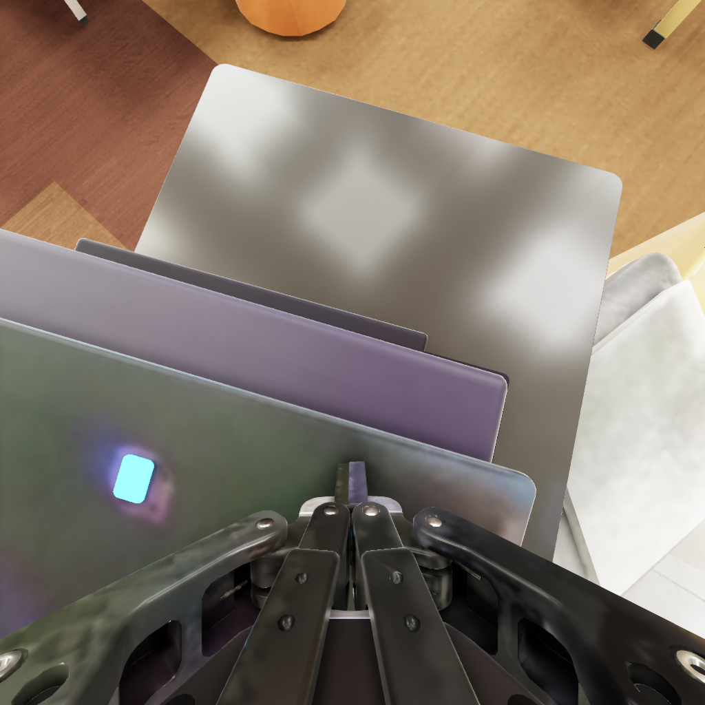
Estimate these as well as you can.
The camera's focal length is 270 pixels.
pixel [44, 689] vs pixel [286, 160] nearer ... Pixel [44, 689]
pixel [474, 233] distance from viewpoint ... 36.7 cm
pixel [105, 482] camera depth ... 13.2 cm
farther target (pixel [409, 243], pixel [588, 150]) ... Pixel [588, 150]
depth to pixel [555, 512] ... 32.3 cm
